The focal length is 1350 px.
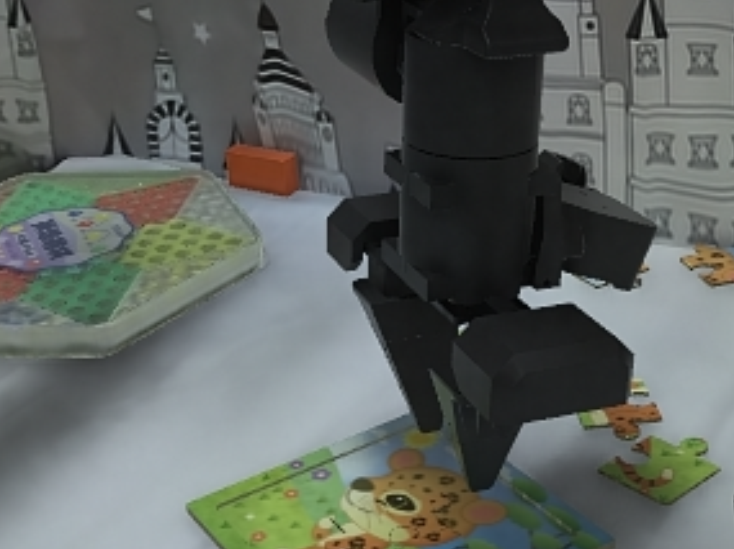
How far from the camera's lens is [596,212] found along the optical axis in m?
0.581

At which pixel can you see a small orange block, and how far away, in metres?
(243, 171), 1.017 metres

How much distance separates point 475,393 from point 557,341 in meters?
0.037

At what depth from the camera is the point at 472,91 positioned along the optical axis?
0.534m

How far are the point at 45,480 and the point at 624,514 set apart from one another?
0.951 ft

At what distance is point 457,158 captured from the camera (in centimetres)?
54.7

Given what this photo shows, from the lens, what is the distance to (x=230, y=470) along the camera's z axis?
69.0cm

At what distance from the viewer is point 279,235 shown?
945 mm

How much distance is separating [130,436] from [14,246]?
23.9 cm

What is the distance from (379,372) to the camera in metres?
0.767

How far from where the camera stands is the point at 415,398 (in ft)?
2.116

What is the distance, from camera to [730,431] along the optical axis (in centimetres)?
69.1

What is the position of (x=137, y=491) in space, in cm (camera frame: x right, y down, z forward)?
(-11.6, 10.9, 67.9)

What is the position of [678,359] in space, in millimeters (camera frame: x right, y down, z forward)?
(170, 46, 757)

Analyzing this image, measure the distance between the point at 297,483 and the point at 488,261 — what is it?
17.3 centimetres
